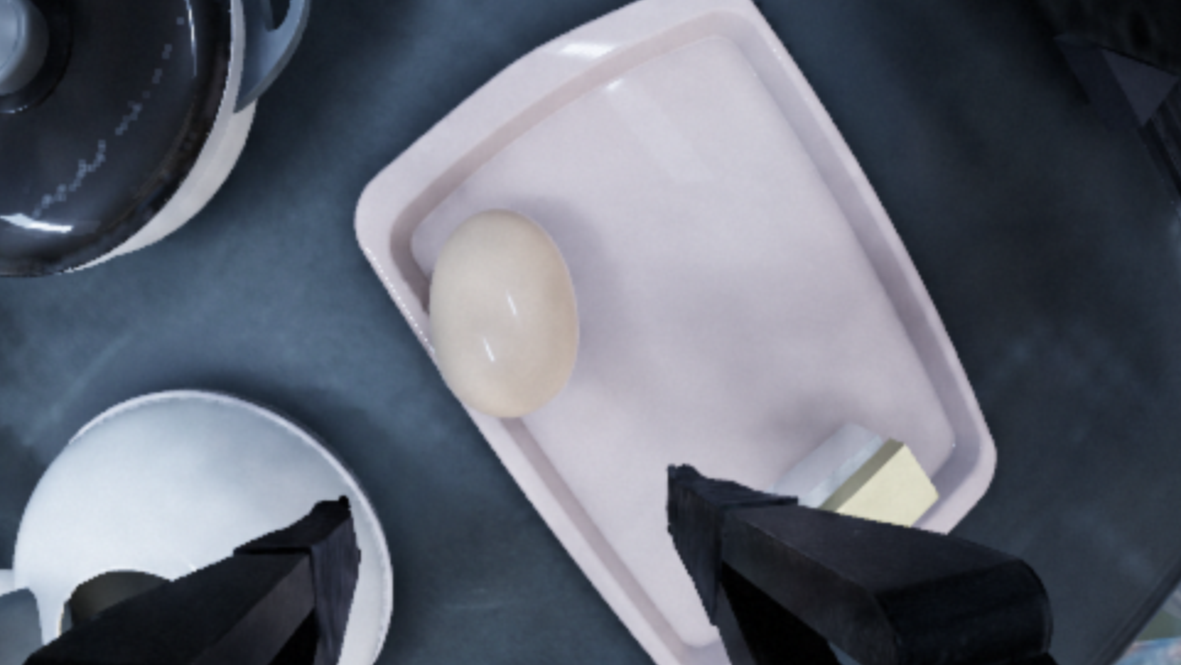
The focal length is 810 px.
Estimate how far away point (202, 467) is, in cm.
19.9
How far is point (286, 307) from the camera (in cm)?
24.8
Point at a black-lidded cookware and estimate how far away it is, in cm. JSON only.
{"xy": [25, 138], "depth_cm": 17.0}
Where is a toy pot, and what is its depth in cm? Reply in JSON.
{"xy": [273, 45], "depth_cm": 19.5}
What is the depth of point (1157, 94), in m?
0.242
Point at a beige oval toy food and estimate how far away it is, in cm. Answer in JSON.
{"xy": [519, 347], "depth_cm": 21.0}
